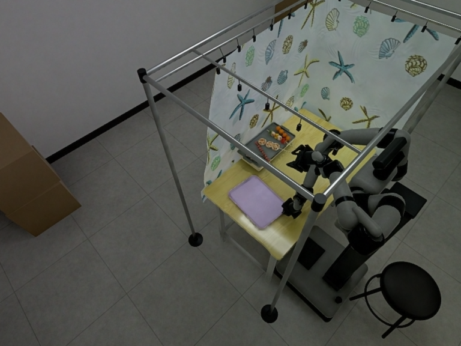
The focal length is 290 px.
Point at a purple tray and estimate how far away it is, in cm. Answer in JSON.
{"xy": [266, 209], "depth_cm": 165.2}
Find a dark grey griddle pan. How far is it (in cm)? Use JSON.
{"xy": [251, 146], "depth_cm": 185.5}
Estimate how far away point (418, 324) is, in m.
1.950
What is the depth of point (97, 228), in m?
2.431
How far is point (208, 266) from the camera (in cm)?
221.9
